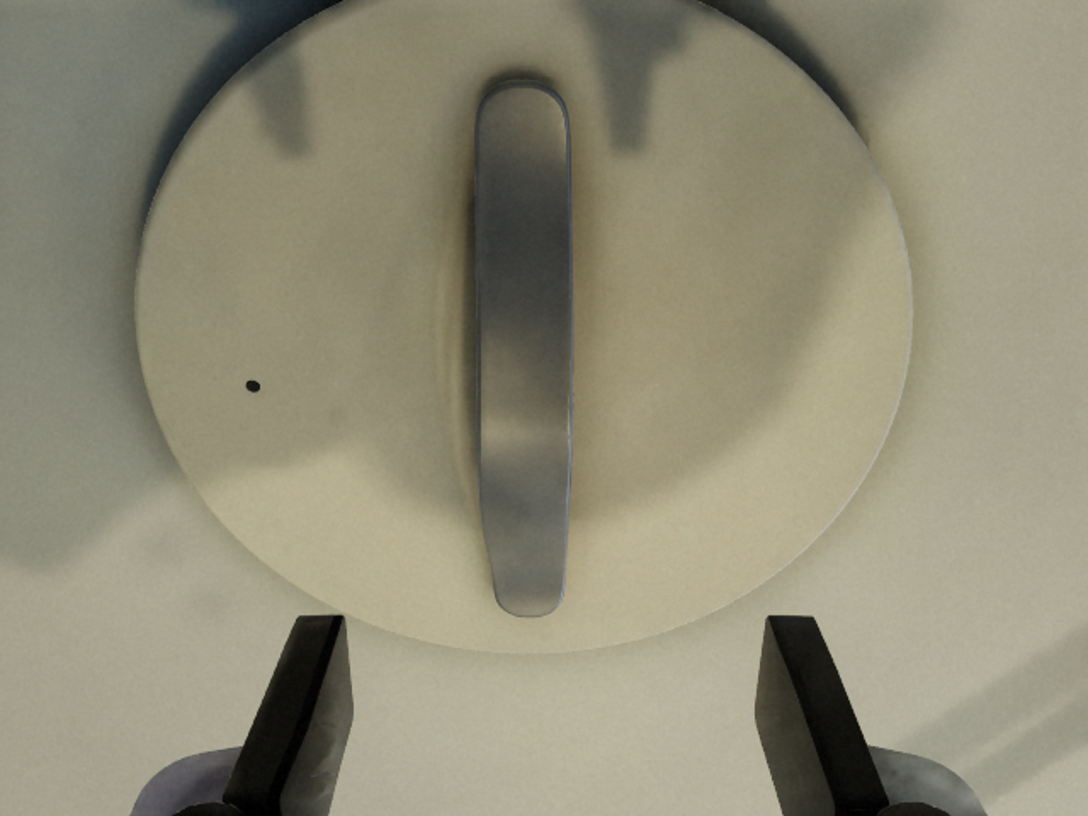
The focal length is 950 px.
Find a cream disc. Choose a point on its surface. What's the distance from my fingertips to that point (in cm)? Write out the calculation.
Where the fingertips would meet: pixel (555, 636), depth ≈ 15.6 cm
Cream disc: pixel (578, 359), depth ≈ 24.4 cm
Ahead = object depth − fingertip depth = 24.4 − 15.6 = 8.8 cm
Right of the fingertips ≈ 0.7 cm
Down from the fingertips ≈ -5.0 cm
Straight-line distance = √(ahead² + right² + down²) = √(8.8² + 0.7² + (-5.0)²) = 10.1 cm
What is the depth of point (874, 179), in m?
0.22
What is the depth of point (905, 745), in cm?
35.3
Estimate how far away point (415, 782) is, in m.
0.36
